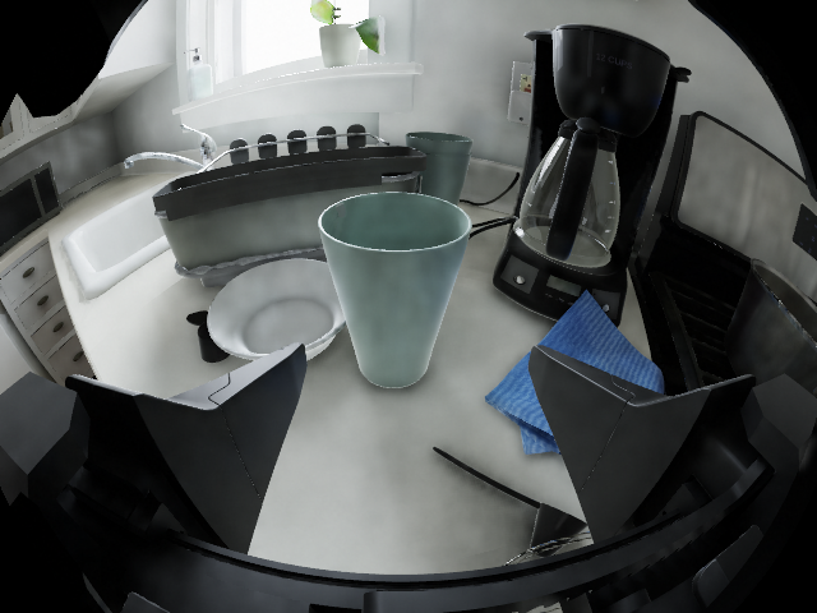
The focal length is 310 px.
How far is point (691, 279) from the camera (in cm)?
34.2
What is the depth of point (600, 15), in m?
0.27
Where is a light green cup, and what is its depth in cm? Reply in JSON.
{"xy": [416, 245], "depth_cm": 22.4}
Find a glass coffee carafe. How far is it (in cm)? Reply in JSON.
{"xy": [571, 227], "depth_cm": 23.1}
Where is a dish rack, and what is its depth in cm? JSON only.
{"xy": [351, 169], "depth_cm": 27.3}
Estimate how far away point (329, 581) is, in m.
0.03
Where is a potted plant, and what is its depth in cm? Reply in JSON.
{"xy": [335, 38], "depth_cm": 45.6}
